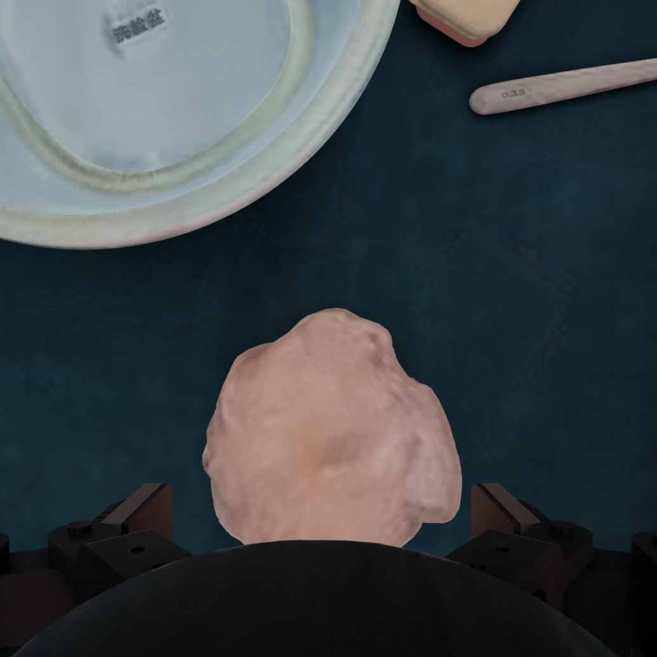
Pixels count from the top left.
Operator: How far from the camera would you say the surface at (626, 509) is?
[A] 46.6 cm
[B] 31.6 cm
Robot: B
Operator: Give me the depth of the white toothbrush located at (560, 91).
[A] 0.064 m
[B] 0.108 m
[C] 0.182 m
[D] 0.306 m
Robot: D
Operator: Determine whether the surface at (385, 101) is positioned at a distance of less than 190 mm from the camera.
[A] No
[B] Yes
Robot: A
